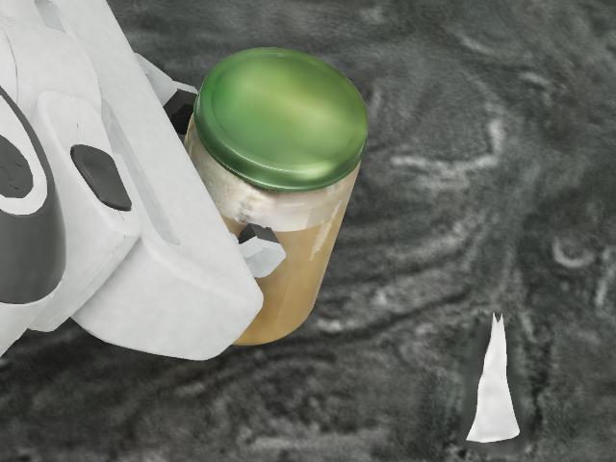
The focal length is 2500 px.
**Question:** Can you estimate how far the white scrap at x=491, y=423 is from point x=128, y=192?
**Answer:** 12.2 inches.

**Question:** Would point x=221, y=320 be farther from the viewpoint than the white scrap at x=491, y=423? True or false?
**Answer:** False.

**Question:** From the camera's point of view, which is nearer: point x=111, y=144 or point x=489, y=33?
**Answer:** Point x=111, y=144.

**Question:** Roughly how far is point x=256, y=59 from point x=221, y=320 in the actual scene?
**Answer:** 5.9 inches.

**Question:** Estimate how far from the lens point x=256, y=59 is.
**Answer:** 44.0 inches.

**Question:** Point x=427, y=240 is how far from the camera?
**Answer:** 51.4 inches.

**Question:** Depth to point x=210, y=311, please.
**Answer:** 39.8 inches.

